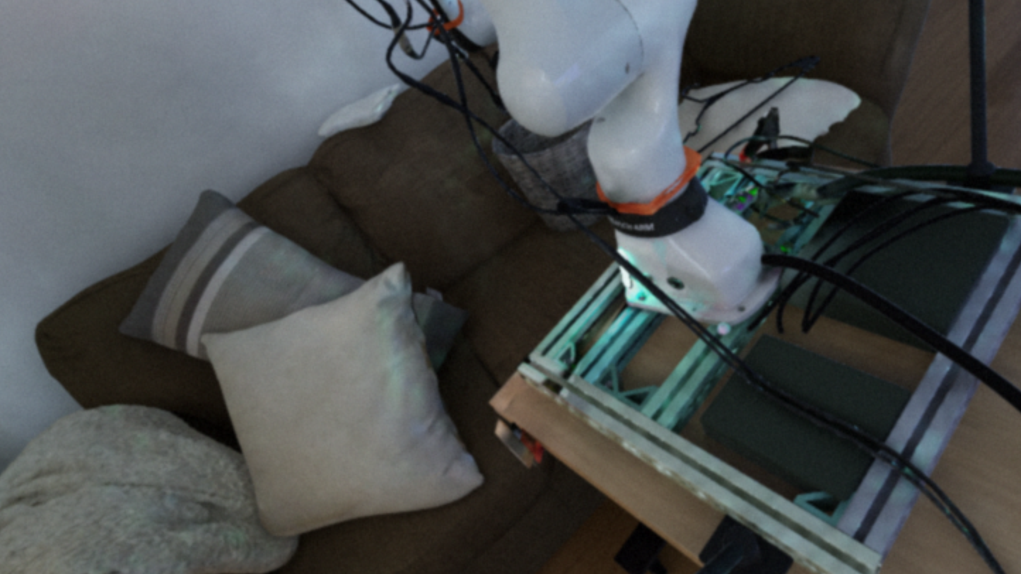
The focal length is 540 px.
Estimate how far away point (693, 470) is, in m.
0.563
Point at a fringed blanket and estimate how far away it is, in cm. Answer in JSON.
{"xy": [143, 484], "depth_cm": 95.4}
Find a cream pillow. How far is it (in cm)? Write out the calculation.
Location: (359, 406)
Endpoints: (303, 309), (377, 514)
Size in the image = √((377 − 303)² + (514 − 309)²) = 218 px
Physical size ≈ 39.9 cm
Distance from the camera = focal length × physical size ÷ size in the image = 540 × 39.9 ÷ 218 = 98.8 cm
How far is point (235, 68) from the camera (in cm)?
131.7
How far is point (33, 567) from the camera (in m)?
0.793
